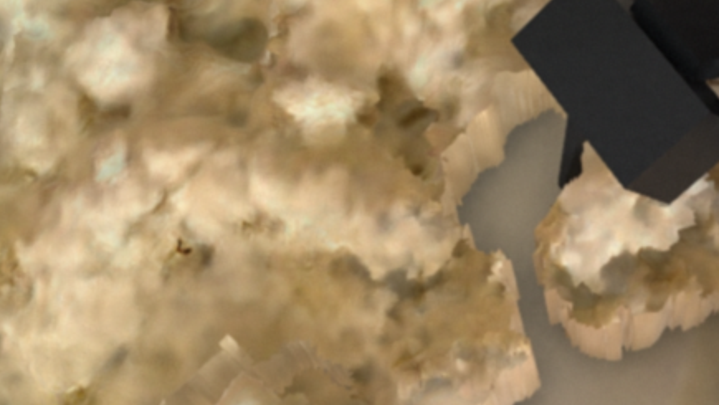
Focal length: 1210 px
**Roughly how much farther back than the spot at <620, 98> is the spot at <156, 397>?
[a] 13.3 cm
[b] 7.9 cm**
a

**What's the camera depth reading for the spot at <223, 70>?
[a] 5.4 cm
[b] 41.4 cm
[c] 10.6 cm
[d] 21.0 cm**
b

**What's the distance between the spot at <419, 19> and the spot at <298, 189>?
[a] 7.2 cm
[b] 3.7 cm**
a

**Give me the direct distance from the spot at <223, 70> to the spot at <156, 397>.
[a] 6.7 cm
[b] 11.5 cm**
b

